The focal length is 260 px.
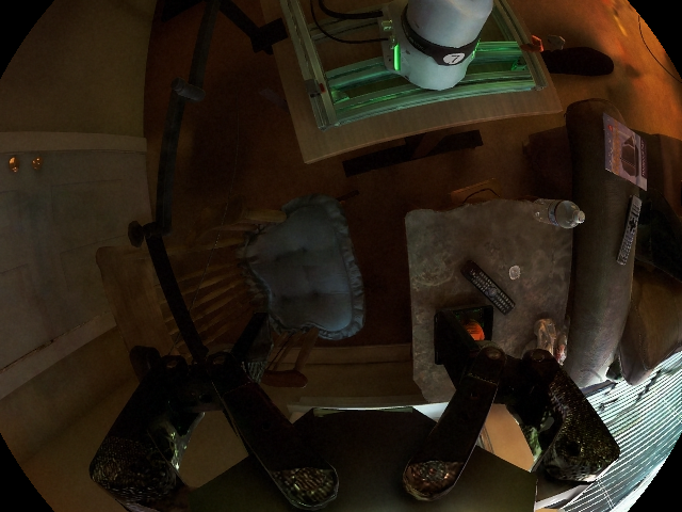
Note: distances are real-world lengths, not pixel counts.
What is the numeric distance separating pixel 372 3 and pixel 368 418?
2.310ft

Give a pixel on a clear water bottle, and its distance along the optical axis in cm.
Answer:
(564, 210), 43.5 cm

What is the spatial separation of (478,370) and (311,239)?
768mm

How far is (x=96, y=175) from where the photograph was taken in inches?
39.51

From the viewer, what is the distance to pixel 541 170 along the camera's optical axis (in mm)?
918

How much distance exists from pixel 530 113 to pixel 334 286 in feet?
2.417

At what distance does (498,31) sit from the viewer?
0.367 meters

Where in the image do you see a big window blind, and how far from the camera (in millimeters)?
[601, 392], 607 millimeters

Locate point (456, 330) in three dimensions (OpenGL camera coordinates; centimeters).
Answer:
(5.1, -3.2, -10.5)

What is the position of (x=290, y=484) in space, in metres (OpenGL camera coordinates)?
(-0.010, -0.045, -0.038)

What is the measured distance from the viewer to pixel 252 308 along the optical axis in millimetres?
899

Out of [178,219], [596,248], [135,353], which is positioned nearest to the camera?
[135,353]

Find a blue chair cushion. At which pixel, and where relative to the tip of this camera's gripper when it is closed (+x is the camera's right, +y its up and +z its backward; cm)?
[319, 257], offset (-7.6, 2.8, -69.3)

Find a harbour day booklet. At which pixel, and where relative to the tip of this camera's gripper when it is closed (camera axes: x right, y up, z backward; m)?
(622, 157), offset (0.730, 0.290, -0.229)

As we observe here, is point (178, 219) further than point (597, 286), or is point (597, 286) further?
point (178, 219)

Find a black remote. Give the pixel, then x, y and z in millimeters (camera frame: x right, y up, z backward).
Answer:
(481, 280), at (372, -64, -634)

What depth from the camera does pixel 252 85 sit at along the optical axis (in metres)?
1.174

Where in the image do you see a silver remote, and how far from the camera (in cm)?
(620,257), 41.6 cm

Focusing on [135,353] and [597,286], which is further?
[597,286]

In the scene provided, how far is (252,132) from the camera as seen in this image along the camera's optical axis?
1.237 metres

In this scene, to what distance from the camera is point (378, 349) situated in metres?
1.353

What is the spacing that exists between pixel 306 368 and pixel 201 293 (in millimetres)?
829

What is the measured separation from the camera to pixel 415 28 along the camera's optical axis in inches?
10.22
